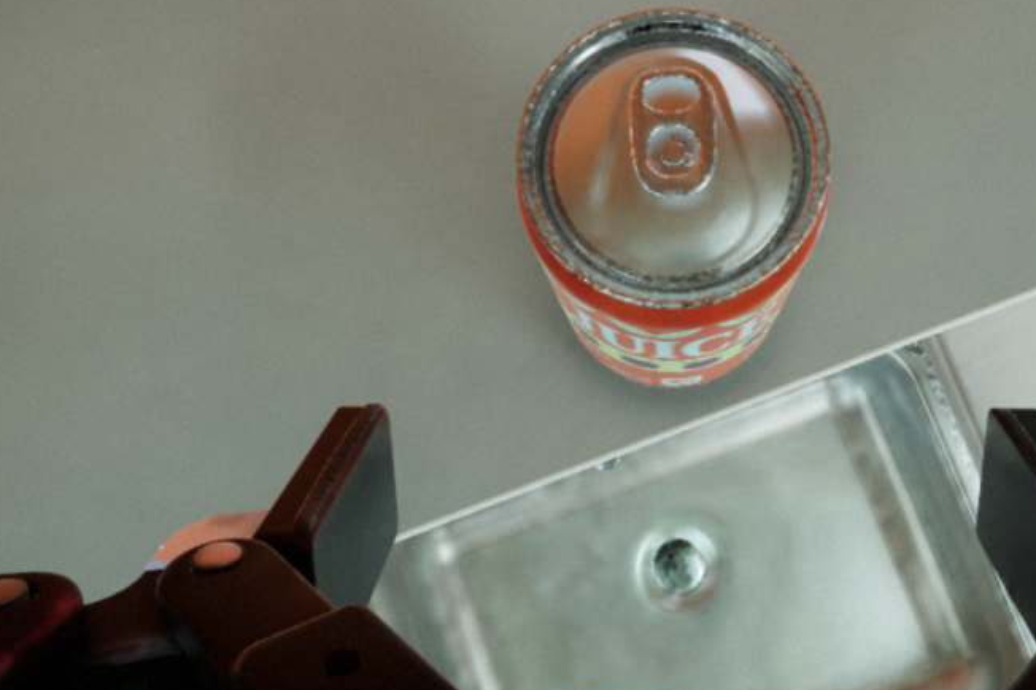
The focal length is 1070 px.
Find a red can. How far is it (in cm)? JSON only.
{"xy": [711, 231], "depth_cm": 18.1}
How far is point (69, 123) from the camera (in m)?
0.296
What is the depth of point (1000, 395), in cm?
78.3
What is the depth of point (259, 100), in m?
0.297
